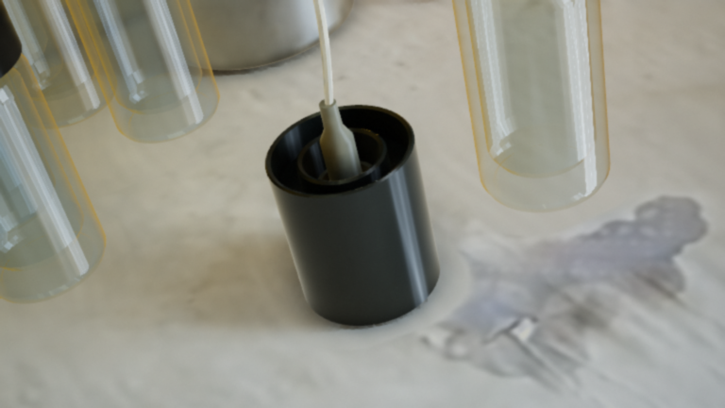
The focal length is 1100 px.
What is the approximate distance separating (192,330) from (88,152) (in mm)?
90

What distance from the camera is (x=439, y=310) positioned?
0.24 meters

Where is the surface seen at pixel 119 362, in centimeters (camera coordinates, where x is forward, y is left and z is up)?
(24.7, 5.5, -3.6)

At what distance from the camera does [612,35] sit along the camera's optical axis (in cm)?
31.3

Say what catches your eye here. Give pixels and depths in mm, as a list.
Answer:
- round bottle (156, 45): 294 mm
- black dropper cap (368, 197): 219 mm

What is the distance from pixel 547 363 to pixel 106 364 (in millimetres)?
99

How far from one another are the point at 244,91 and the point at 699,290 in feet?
0.50

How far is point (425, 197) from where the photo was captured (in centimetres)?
23.5

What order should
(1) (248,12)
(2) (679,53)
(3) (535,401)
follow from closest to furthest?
(3) (535,401), (2) (679,53), (1) (248,12)

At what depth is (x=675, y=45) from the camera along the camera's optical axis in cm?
30.3

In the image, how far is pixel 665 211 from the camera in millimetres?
251

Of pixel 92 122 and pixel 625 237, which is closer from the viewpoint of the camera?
pixel 625 237

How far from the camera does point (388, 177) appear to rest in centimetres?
21.9

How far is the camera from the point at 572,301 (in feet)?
0.77

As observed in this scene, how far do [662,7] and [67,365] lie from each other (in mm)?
194

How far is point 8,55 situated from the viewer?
0.778 ft

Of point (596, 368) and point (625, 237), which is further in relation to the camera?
point (625, 237)

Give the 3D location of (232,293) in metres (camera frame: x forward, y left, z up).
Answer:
(0.258, 0.031, -0.021)
